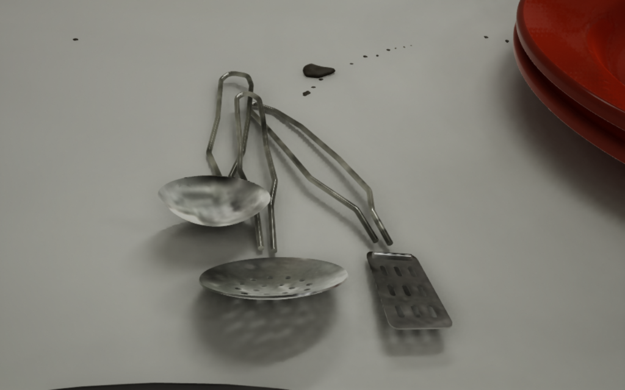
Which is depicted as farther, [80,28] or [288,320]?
[80,28]

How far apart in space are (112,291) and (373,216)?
0.094 metres

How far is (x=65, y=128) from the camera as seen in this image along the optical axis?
34.3 cm

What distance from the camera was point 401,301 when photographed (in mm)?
250

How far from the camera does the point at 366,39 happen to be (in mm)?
427

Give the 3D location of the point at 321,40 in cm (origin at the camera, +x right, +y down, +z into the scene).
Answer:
(0.5, -8.2, 42.4)

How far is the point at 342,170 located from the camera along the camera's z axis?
0.323 m

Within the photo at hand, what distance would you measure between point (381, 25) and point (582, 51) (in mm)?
124

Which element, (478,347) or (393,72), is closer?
(478,347)

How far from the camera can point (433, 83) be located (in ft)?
1.272

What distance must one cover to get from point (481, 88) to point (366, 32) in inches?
3.18

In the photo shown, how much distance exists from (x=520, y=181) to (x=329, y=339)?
119 mm

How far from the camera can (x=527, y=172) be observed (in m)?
0.326

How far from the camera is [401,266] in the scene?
26.9 centimetres

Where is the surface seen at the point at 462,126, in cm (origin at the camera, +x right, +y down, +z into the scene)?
(6.6, -3.0, 35.4)

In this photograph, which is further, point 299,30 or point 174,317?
point 299,30

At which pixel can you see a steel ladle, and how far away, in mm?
(247, 201), 268 mm

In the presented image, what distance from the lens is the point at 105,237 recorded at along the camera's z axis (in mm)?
283

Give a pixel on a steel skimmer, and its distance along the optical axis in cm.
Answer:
(262,270), 26.7 cm
